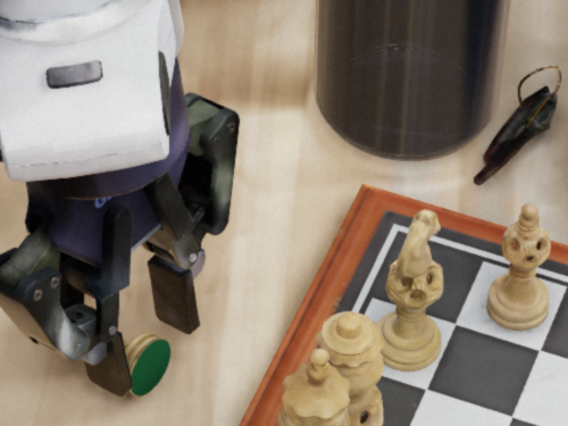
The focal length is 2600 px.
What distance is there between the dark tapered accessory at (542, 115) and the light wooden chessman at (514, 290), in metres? ~0.14 metres
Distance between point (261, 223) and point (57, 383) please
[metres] ~0.13 metres
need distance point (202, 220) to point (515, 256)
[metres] ~0.14 metres
